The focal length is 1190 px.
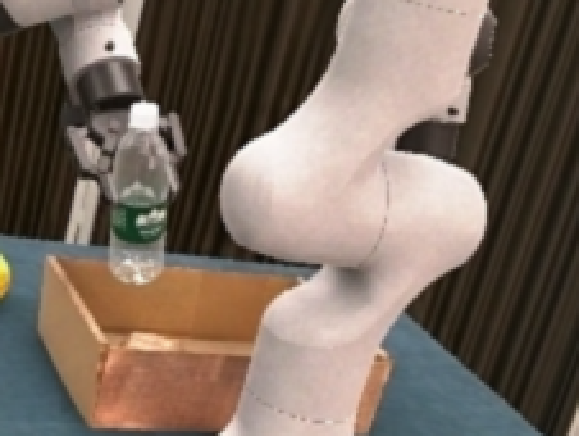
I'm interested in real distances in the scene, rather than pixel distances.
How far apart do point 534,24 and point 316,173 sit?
109.6cm

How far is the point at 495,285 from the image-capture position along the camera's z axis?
81.21 inches

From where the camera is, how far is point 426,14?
986mm

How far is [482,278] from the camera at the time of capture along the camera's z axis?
2.080m

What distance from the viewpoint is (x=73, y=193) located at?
7.263ft

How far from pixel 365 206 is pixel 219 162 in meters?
1.199

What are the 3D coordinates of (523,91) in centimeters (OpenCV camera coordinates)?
(38.3, -20.8, 201.8)

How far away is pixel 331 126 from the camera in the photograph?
1.016 metres

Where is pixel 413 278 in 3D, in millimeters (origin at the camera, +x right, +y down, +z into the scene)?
(111, 54, 1081)

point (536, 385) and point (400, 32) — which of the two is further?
point (536, 385)

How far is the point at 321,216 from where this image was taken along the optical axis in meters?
1.019

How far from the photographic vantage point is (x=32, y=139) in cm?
213.3

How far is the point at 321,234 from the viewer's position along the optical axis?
1.026 meters

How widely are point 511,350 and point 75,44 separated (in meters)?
1.005

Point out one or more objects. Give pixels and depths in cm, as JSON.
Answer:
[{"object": "clear water bottle", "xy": [147, 247], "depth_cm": 136.2}]

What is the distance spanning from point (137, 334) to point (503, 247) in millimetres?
783
